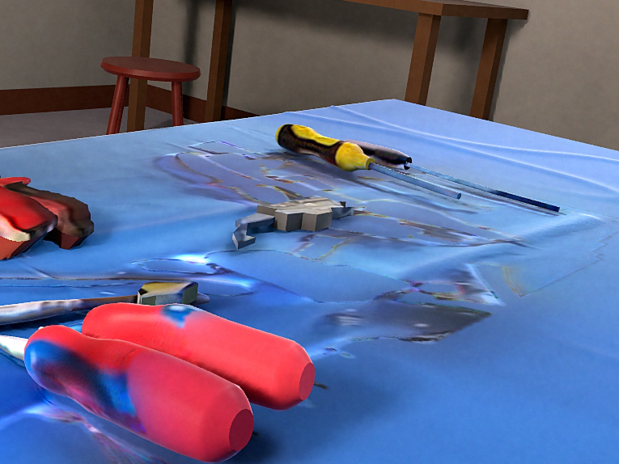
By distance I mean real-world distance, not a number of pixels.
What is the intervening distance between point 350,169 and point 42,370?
459 mm

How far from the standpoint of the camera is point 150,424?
0.298 metres

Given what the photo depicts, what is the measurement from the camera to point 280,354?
323mm

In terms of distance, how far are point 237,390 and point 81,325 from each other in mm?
105

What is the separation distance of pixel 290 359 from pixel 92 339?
0.079 m

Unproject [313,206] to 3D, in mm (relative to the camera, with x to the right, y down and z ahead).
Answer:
(3, -18, 618)

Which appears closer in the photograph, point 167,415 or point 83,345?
point 167,415

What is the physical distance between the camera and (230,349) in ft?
1.074

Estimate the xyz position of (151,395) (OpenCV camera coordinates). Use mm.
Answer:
(-55, 57, 299)

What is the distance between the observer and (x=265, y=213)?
596 mm

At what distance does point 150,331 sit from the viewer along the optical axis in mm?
339

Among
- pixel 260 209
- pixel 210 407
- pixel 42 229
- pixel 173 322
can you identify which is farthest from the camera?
pixel 260 209

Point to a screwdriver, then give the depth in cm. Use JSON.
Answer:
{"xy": [377, 152], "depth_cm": 80.1}

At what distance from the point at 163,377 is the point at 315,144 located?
1.642ft

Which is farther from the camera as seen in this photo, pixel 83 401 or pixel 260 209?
pixel 260 209

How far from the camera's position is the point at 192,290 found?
0.432 metres

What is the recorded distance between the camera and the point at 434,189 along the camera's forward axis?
70.2 cm

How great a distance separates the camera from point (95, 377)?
0.313 m
